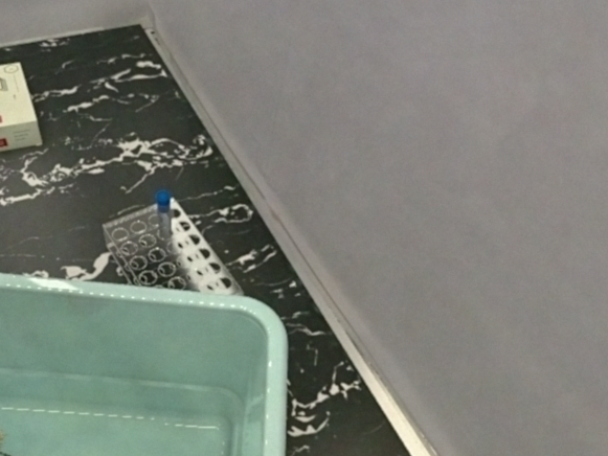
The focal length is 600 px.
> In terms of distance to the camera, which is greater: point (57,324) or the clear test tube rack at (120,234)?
the clear test tube rack at (120,234)
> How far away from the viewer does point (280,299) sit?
0.566 m
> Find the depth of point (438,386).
0.484 m
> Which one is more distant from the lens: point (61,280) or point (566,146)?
point (61,280)
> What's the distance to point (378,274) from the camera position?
0.510 m
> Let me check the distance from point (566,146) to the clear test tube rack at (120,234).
0.402 m
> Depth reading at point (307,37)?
0.504 m
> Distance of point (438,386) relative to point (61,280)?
0.299 m
